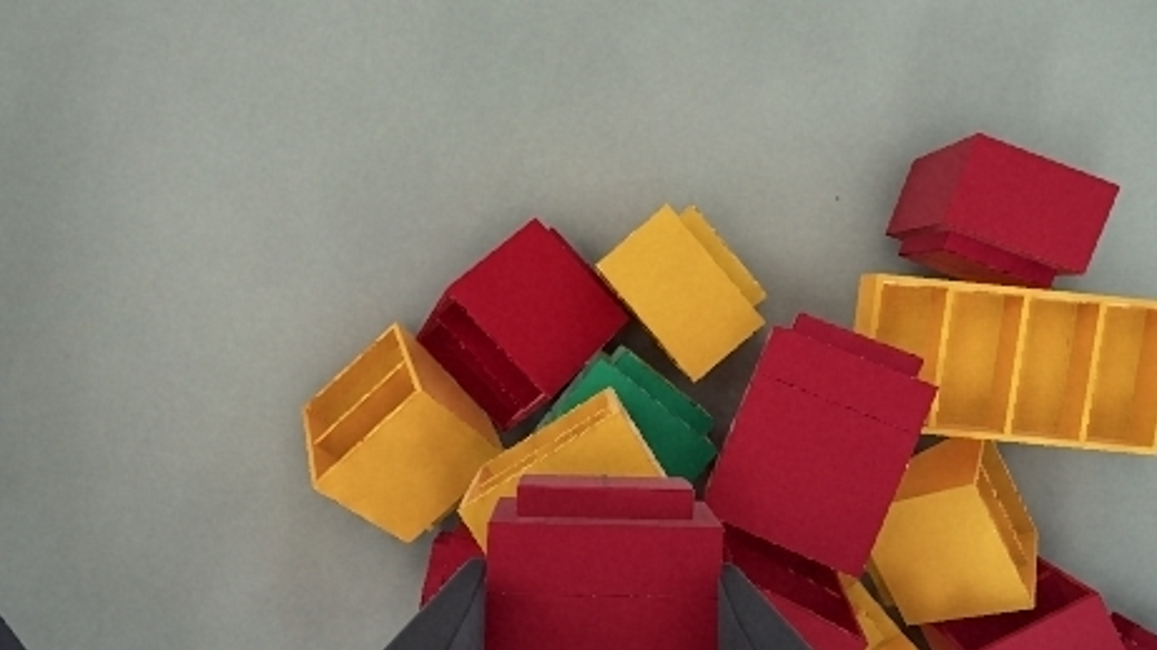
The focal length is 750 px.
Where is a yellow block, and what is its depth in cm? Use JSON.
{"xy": [688, 294], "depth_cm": 15.4}
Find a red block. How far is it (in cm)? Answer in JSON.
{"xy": [636, 586], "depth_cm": 10.1}
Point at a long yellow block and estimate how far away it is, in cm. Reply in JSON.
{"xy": [1120, 400], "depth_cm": 16.5}
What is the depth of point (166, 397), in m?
0.188
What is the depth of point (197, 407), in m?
0.188
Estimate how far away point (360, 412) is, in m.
0.173
